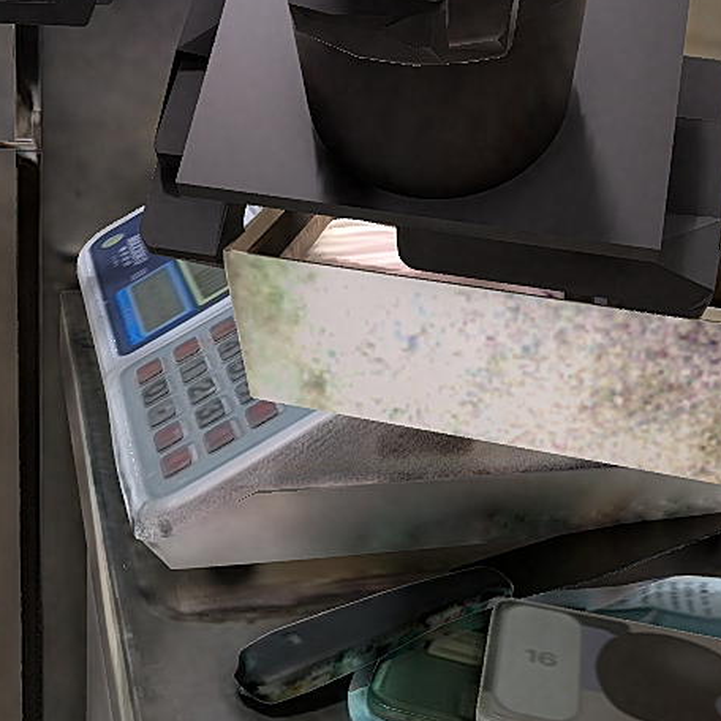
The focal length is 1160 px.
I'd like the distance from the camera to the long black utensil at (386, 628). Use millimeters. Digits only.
438
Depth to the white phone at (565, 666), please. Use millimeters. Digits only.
424
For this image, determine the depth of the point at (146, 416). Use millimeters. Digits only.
510
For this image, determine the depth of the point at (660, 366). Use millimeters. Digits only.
270
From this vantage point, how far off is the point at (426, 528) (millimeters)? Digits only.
498
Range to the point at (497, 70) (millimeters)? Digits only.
203
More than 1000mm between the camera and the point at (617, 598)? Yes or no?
No
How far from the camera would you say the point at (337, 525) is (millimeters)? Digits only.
481
